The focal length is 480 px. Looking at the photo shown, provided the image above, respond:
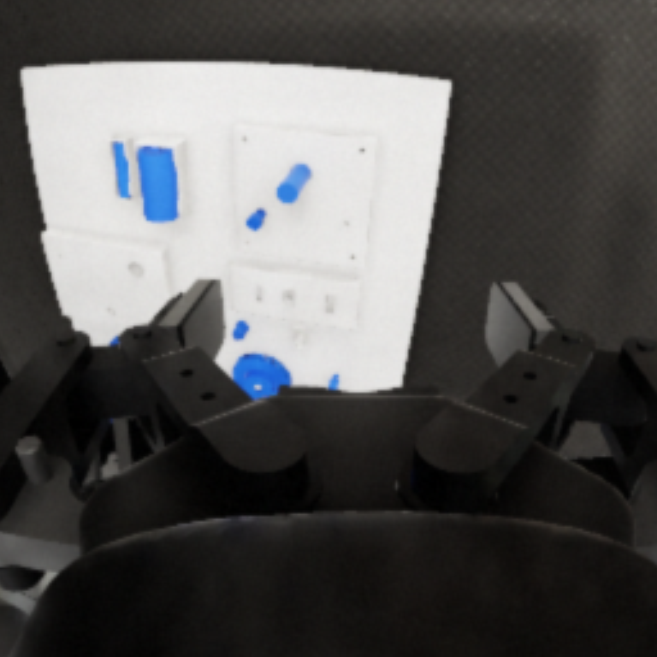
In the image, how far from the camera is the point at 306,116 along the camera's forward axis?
0.329 metres

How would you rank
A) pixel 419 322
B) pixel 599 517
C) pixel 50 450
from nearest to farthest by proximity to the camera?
pixel 599 517, pixel 50 450, pixel 419 322

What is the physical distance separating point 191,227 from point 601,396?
0.374 metres

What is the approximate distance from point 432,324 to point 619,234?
0.608ft

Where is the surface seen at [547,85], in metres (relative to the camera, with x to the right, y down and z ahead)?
(0.157, -0.168, 0.286)

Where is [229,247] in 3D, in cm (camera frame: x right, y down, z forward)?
(-8.7, -7.0, 41.3)

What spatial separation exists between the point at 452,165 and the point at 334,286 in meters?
0.141

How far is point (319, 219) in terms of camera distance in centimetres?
37.1

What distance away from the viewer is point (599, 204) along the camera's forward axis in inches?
13.08

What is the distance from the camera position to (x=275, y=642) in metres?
0.022

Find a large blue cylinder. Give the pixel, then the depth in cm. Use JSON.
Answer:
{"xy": [162, 186], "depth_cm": 35.4}

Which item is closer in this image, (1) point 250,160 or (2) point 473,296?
(1) point 250,160

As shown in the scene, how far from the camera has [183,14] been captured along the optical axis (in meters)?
0.298

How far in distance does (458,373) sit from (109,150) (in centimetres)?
38.9

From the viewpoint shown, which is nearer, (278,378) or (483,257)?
(483,257)

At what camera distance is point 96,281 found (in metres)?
0.453

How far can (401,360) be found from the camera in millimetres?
457

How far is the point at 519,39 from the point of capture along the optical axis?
0.270m
